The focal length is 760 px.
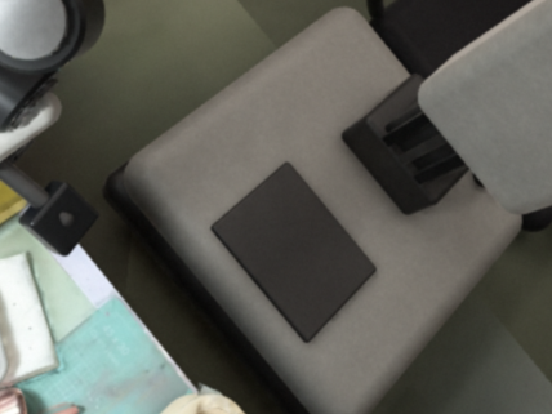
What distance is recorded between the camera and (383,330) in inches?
42.22

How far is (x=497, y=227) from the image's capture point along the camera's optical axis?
118.0cm

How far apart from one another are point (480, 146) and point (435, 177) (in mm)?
285

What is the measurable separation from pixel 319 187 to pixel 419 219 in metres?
0.17

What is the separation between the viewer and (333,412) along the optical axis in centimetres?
103.5

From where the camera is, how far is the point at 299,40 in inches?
44.82

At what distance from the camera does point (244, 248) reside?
40.04 inches

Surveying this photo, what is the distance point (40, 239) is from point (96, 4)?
0.20 metres

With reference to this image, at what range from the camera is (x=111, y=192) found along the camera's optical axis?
1.08 m

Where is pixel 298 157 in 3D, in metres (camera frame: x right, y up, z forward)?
(0.033, 0.071, 1.081)

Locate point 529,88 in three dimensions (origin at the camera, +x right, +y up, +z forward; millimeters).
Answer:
(216, 101, 627)

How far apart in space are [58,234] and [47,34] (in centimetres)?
19.2

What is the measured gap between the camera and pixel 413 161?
3.425 feet

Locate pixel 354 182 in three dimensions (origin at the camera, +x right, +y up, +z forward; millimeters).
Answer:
(115, 37, 1105)

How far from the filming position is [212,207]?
3.348ft

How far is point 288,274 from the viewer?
1.03 meters
